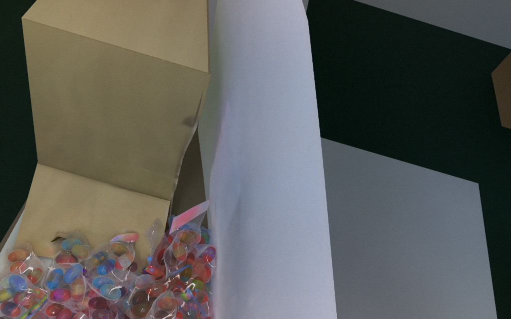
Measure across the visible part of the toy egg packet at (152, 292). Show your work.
Real size ≈ 15.4 cm
Edge pixels: (127, 315), (184, 266)
Apparent size = √((184 - 127)² + (315 - 266)²) = 75 px
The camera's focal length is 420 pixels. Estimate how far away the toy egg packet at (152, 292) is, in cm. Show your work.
Depth = focal length × real size / apparent size = 420 × 15.4 / 75 = 86.2 cm
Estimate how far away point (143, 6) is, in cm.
81.6
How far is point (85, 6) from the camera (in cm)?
78.3
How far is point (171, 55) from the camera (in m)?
0.76
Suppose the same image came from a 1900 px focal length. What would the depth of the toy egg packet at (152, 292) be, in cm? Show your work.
Depth = focal length × real size / apparent size = 1900 × 15.4 / 75 = 390.1 cm
